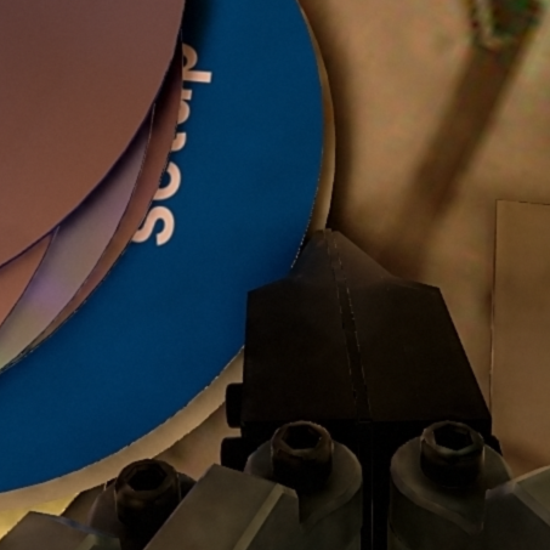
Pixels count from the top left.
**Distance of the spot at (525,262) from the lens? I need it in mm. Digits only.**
136

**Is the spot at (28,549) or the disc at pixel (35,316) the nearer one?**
spot at (28,549)

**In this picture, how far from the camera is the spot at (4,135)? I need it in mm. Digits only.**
129

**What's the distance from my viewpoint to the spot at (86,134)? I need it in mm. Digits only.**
129

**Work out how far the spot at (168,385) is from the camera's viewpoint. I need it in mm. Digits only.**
128

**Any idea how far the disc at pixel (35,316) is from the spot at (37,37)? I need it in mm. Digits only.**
46

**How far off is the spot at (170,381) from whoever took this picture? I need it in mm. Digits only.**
128

